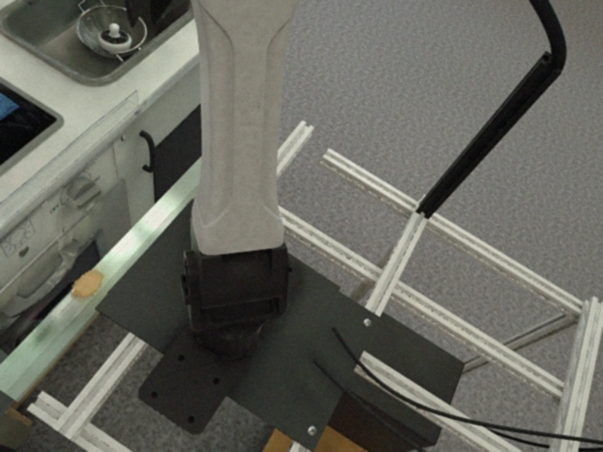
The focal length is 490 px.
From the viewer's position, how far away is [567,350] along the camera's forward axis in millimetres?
1355

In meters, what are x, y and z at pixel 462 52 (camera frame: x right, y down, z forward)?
(0.618, -0.668, 1.897)

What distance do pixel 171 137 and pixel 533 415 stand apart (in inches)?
43.40

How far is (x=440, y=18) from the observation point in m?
1.972

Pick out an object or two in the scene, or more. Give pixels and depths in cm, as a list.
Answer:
- oven knob (77,188): 60.1 cm

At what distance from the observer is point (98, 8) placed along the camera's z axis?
2.421ft

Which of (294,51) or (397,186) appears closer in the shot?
(397,186)

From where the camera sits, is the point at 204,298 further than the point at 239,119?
Yes

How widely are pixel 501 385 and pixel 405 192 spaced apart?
594 mm

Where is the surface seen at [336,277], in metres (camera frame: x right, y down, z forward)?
(0.093, 0.135, 1.301)

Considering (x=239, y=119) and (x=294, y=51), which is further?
(x=294, y=51)

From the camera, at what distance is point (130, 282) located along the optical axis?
51.0cm

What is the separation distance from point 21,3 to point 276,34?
547mm

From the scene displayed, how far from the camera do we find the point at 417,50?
184.0 centimetres

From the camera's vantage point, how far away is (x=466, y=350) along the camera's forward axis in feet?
4.214

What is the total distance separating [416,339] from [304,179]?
676 millimetres

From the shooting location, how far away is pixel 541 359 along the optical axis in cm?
132.3

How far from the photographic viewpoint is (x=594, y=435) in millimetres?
1252
